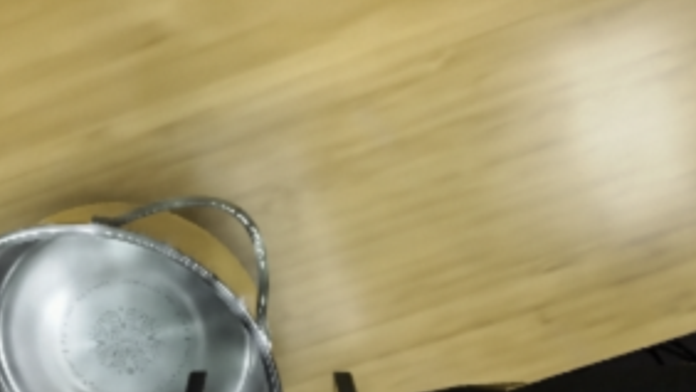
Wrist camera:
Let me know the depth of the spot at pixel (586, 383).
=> Around 8.0cm.
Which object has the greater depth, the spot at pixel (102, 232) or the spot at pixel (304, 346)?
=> The spot at pixel (304, 346).
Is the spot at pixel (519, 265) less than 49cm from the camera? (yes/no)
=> Yes.
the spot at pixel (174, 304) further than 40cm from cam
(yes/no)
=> No.
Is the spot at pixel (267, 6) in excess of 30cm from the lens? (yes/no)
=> No.
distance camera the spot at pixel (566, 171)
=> Around 23.5cm.
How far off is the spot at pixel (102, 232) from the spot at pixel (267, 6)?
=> Around 10.0cm.
